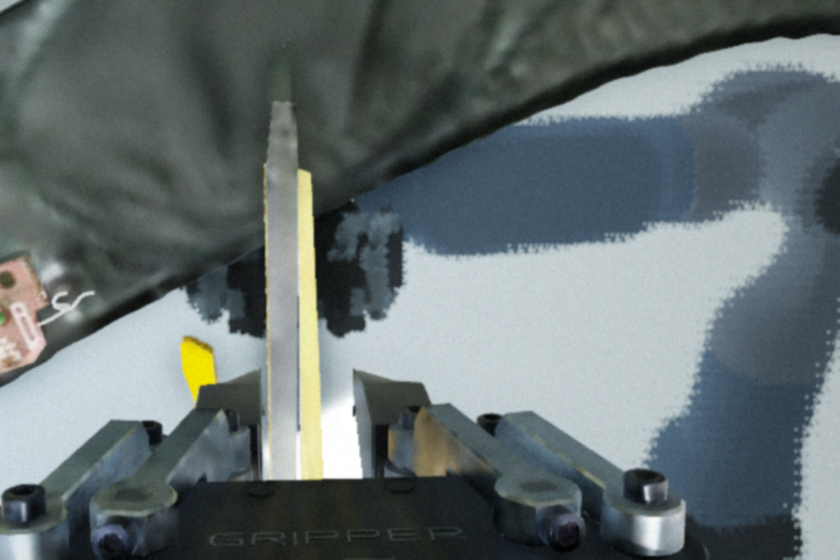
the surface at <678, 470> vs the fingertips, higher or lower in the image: lower
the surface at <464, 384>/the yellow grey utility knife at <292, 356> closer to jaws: the yellow grey utility knife
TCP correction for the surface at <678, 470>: right 4.2 inches and down 1.4 inches
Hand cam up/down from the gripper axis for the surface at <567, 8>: up
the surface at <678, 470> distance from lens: 10.9 inches
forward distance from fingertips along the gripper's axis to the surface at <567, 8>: 0.8 inches
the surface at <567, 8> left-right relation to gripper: right
